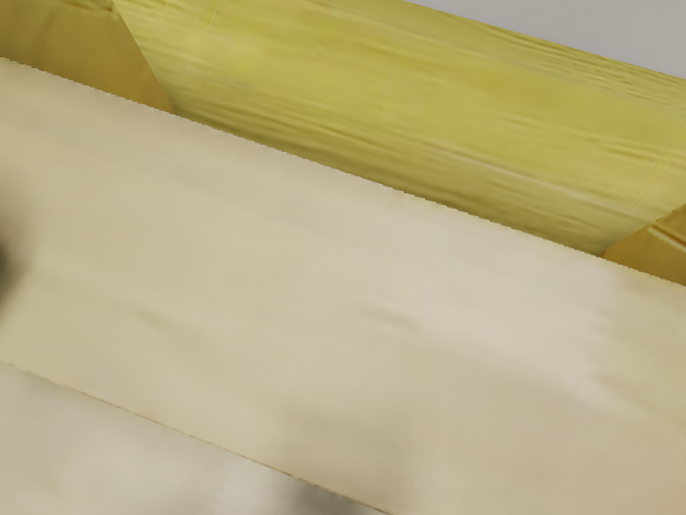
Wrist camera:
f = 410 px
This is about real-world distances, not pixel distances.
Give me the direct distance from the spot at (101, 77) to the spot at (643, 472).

A string stretched from the spot at (101, 77) to the spot at (643, 472) would measure 213mm.

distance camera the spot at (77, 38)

The distance from the camera to the spot at (77, 38) is 157mm.

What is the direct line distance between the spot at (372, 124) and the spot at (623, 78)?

Measured in 3D, the distance from the spot at (372, 124) to the spot at (623, 78) is 141mm.

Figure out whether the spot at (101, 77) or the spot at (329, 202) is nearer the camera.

In the depth comparison of the spot at (329, 202) and the spot at (101, 77), the closer one is the spot at (329, 202).

